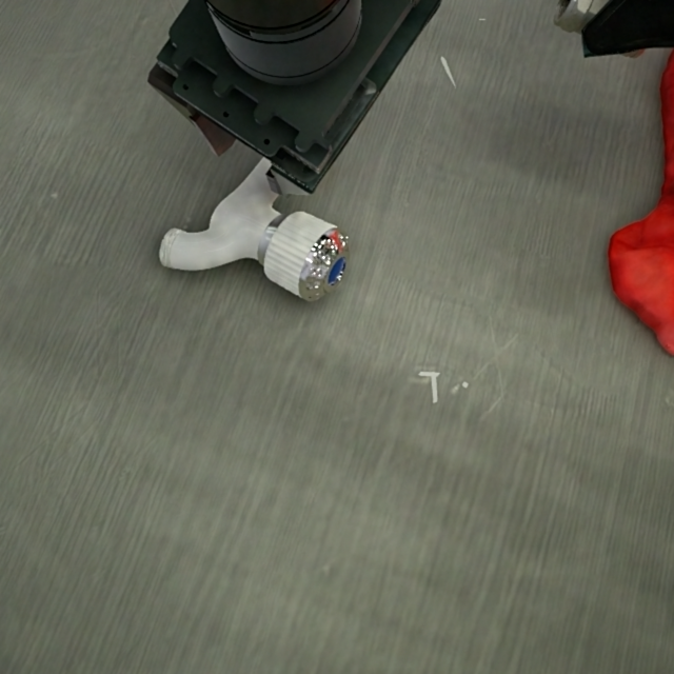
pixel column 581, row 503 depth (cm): 43
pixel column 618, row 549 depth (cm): 42
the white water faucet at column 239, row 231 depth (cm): 45
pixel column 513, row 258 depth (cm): 48
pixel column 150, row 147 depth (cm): 50
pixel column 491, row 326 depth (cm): 46
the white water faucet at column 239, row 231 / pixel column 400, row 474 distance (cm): 14
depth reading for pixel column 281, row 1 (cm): 28
